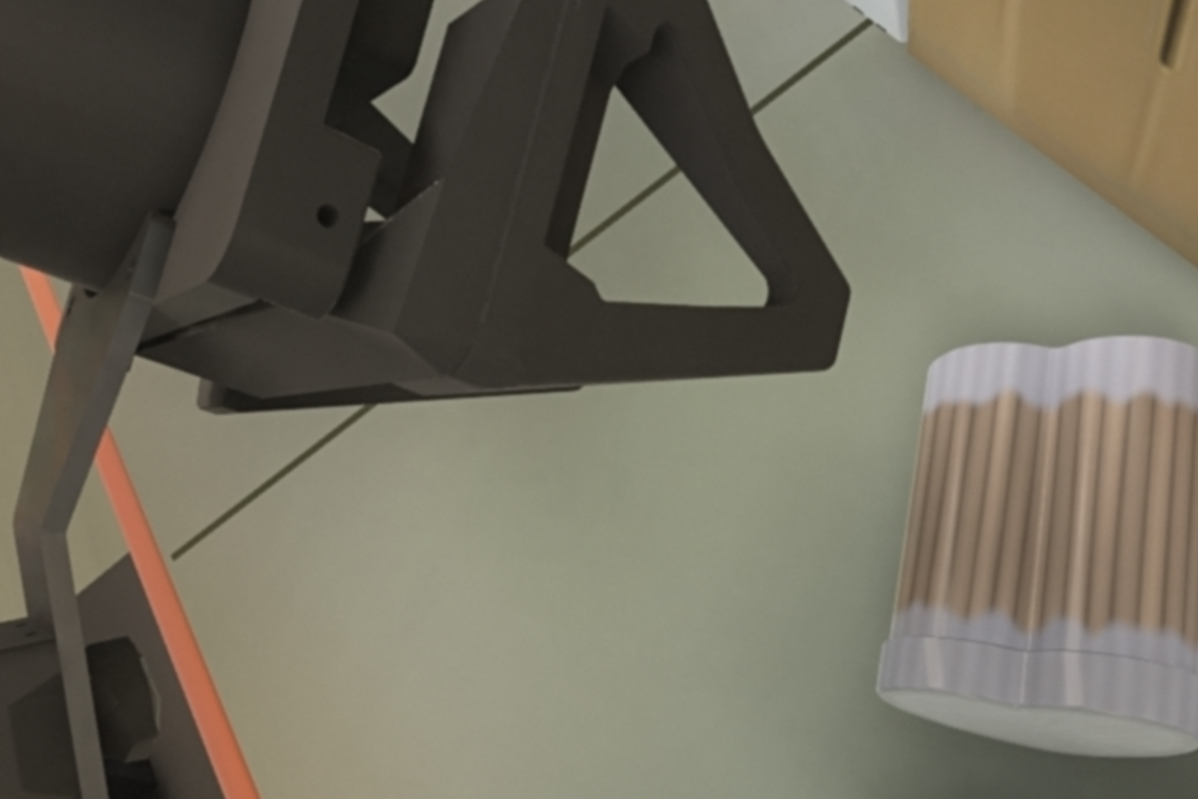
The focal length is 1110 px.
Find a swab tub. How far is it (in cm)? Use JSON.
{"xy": [1036, 488], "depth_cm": 21.7}
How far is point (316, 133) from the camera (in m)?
0.116
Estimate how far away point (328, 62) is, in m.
0.117
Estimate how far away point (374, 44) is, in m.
0.158
